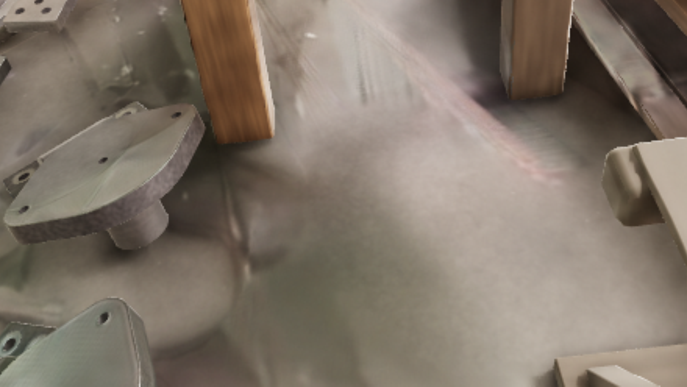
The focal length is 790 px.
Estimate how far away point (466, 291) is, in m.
0.598
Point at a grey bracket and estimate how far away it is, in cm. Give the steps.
Position in the image: (119, 166)
Edge pixels: (22, 243), (202, 135)
Size in the image = √((202 - 22)² + (243 - 135)²) = 210 px
Real size ≈ 16.3 cm
Depth = focal length · real size / size in the image = 790 · 16.3 / 210 = 61.3 cm
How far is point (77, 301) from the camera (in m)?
0.643
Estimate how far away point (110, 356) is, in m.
0.504
